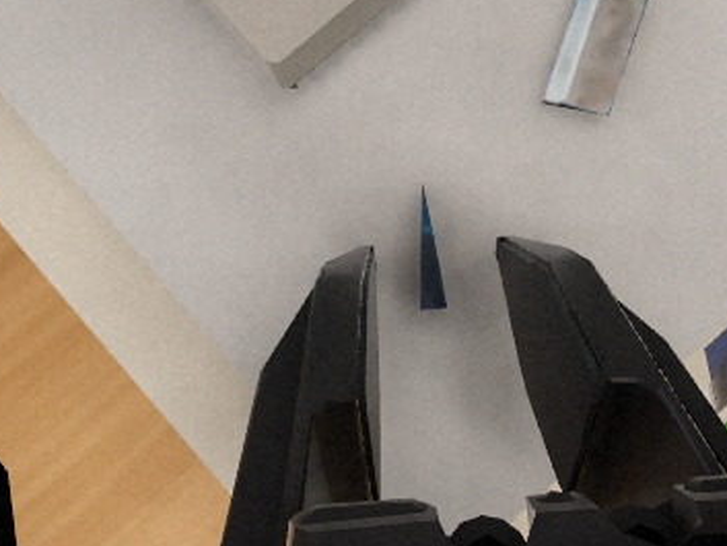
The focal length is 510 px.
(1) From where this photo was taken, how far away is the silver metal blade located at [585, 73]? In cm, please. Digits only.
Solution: 13
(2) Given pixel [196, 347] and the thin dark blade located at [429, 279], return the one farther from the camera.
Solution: pixel [196, 347]
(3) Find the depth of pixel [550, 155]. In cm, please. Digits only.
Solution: 13
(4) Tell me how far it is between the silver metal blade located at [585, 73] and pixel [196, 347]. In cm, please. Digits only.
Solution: 13
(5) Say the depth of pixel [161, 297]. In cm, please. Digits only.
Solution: 15
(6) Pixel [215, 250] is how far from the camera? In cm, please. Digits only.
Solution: 14
